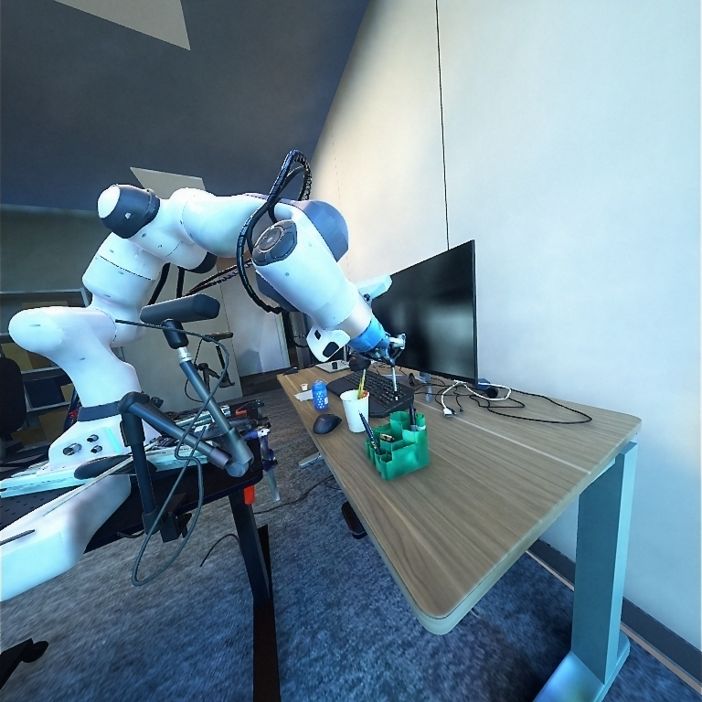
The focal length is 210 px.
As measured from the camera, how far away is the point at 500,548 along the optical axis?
11.20 inches

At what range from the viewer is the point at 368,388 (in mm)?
877

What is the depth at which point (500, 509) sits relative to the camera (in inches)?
13.32

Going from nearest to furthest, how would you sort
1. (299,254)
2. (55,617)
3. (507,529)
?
(299,254), (507,529), (55,617)

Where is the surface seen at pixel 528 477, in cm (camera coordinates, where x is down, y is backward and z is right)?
(24.0, -39.3, 33.8)

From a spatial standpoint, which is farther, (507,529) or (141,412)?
(141,412)

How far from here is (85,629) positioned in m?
0.822

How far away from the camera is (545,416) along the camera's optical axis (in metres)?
0.587

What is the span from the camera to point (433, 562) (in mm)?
278

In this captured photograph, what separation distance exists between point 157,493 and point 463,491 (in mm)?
647

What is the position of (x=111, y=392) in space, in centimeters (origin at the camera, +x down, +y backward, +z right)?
(10.8, -53.6, -62.0)

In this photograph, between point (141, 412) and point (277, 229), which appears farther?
point (141, 412)

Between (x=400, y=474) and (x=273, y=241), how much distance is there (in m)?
0.473

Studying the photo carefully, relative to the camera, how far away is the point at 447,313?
68.2 cm

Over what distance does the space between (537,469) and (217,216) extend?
0.786 meters

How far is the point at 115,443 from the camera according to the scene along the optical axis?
20.87 inches

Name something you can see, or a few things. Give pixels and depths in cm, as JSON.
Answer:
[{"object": "green pen holder", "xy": [396, 455], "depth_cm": 42.4}]

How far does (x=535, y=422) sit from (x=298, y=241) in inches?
28.52
